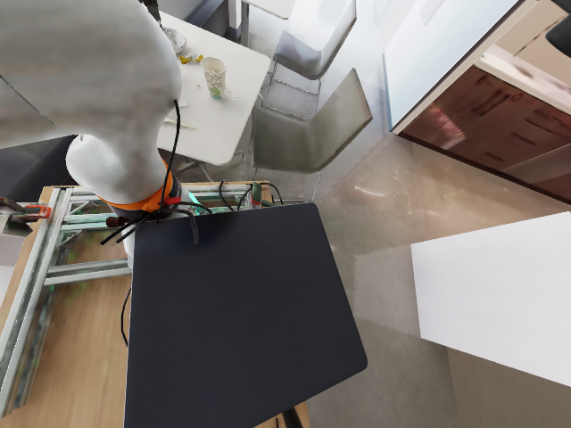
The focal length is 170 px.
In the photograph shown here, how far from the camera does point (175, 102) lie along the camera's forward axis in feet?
0.650

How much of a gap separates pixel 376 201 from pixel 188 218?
5.876 ft

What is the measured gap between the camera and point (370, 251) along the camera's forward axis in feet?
4.847

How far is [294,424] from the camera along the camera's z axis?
0.332 meters

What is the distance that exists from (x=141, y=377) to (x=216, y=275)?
151 millimetres

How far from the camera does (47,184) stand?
2.352ft

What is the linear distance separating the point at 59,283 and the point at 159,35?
0.523m

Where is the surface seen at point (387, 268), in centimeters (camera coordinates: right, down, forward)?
(89.6, 48.1, 145.4)

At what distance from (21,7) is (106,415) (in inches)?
23.58

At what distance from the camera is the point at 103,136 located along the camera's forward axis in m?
0.183

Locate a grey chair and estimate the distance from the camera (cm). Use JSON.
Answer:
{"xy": [329, 132], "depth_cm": 104.6}

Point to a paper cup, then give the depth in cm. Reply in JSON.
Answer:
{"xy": [216, 78], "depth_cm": 61.7}

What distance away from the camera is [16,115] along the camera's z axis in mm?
132

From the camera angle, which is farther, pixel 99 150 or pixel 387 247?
pixel 387 247

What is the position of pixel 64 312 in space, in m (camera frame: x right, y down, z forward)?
(-0.483, 0.216, 0.363)

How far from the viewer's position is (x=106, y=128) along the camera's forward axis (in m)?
0.175

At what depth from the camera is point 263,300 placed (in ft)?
0.971

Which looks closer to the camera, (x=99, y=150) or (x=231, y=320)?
(x=99, y=150)

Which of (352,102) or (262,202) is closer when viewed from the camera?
(262,202)
